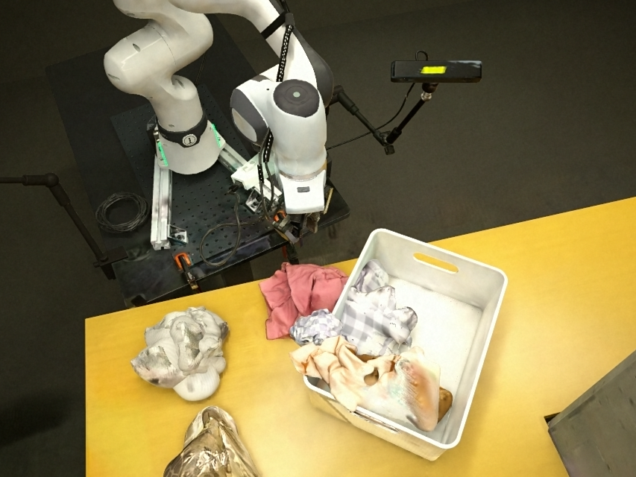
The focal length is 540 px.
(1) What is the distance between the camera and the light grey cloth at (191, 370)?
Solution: about 1.073 m
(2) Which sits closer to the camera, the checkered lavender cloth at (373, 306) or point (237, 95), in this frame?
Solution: point (237, 95)
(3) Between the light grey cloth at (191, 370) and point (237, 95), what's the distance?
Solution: about 0.551 m
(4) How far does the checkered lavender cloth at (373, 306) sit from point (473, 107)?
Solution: about 1.850 m
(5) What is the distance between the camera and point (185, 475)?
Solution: about 0.928 m
